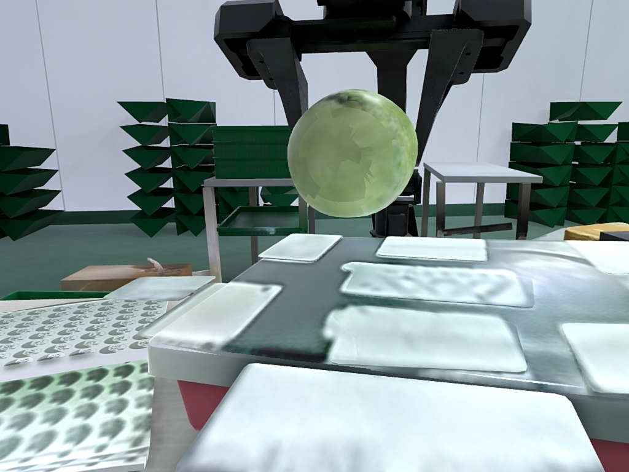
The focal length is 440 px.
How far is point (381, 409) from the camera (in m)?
0.153
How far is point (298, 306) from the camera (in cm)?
24.2
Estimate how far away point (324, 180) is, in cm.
20.1
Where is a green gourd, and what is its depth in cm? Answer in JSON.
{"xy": [370, 135], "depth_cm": 19.4}
